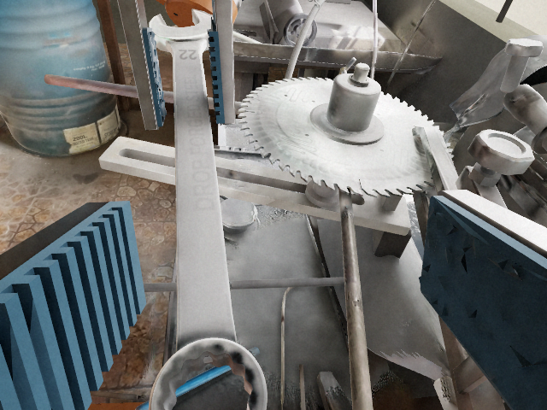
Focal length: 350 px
Prompt: If the hand keeps moving straight where it points, how far until the fingertips are level with the circular saw blade at (282,137)?
A) 171 mm
B) 114 mm
C) 256 mm
D) 383 mm
Response: C) 256 mm

Prompt: left/right distance from the fingertips to the circular saw blade at (282,137)
Response: Right by 12 mm.

Prompt: Fingertips: closer than 30 mm to the silver combination wrench at (199,238)?
A) Yes
B) No
Response: B) No

Prompt: How far ahead of your fingertips is the point at (399,147), counting only the way the gripper faces?
A) 266 mm
B) 180 mm
Response: A) 266 mm

Prompt: Is the separation between the point at (196,188) and the tool tip below 50 mm?
A) No
B) Yes
Response: A) No

